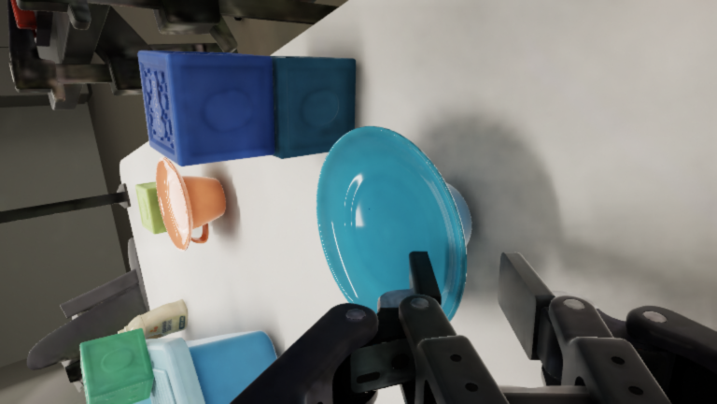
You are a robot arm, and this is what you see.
Euclidean distance to the green cube at column 116, row 363 from fingertips (centimeters): 37.9
EE-frame vertical error the blue cube at column 232, row 89 (centimeters; positive means down): -6.5
the dark blue cube at column 313, row 106 vertical alignment error from the gripper's centerline, hand camera (centimeters; positive means down): -5.5
the surface at column 174, row 137 target offset from the gripper tips (centimeters; use signs: + is right and down and forward): -13.2, -4.3, 5.7
offset to the surface at column 357, row 86, gripper frame (centimeters; count right and down and forward as positive): -4.4, -6.5, 11.8
lateral correction for the dark blue cube at column 313, row 106 (centimeters; use signs: + is right): -6.9
camera depth of the orange plate at column 169, row 202 (centimeters): 47.0
